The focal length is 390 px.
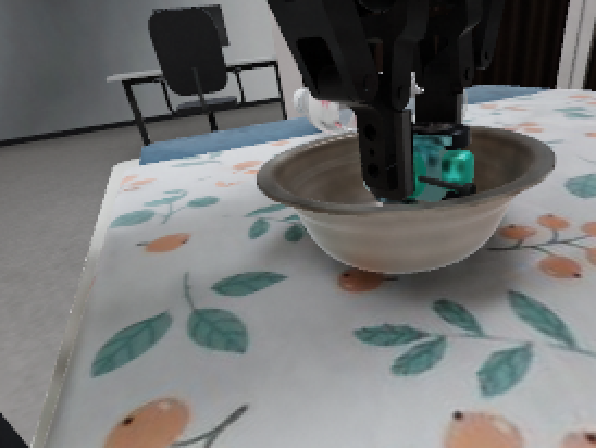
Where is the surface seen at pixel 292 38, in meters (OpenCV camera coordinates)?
(0.002, -0.060, 0.134)

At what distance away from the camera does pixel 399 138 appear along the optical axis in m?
0.153

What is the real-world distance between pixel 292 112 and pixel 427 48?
3.617ft

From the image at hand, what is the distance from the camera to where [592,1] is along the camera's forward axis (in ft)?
1.919

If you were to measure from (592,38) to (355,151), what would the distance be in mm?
653

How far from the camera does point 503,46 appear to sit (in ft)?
2.356

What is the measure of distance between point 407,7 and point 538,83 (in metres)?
0.732

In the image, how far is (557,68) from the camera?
2.146 feet

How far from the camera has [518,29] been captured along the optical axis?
2.255 feet

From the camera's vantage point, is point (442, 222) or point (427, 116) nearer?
point (442, 222)

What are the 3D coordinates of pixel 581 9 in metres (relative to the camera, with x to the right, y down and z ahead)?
(0.483, -0.354, 0.599)

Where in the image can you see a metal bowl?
(336, 188)

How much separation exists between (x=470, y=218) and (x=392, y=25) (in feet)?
0.240

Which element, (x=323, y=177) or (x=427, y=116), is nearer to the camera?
(x=427, y=116)

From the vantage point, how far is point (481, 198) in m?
0.121

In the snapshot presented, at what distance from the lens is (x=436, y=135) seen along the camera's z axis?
0.533 feet

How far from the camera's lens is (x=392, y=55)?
136mm
